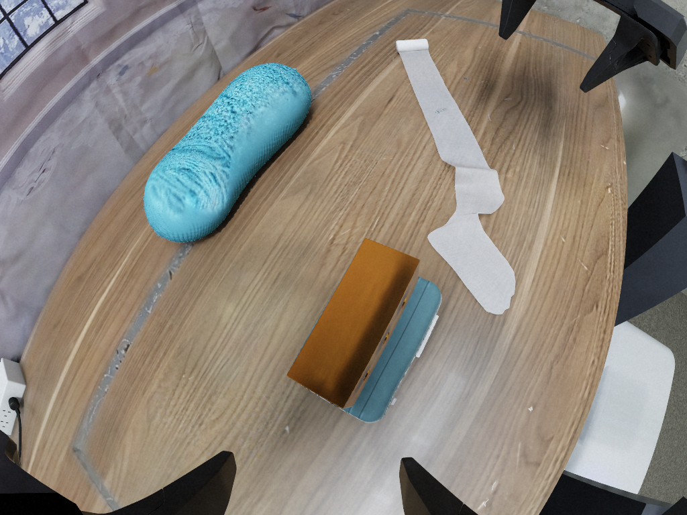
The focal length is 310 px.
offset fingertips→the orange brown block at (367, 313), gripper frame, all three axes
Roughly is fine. 3 cm to the right, 4 cm up and 9 cm forward to get there.
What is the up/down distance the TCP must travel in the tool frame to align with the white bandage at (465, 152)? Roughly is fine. Around 18 cm up, I think.
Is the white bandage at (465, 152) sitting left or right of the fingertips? From what I can see, right.
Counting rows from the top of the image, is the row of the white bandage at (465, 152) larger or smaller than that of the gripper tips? The row number is smaller for the white bandage at (465, 152).
